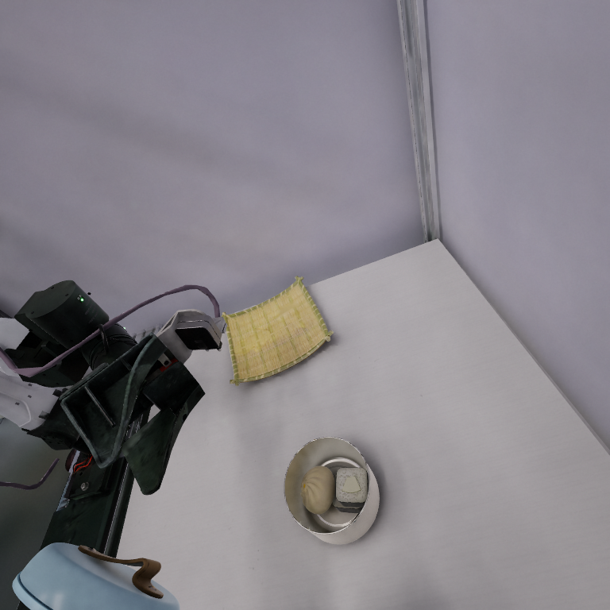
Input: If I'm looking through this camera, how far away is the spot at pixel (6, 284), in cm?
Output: 77.3 centimetres.
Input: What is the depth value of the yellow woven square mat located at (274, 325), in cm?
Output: 74.0 centimetres.
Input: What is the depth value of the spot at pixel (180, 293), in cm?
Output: 85.4 centimetres.
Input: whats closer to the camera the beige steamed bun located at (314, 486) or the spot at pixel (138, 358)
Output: The spot at pixel (138, 358).
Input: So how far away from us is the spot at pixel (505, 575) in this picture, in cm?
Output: 36.5 centimetres.
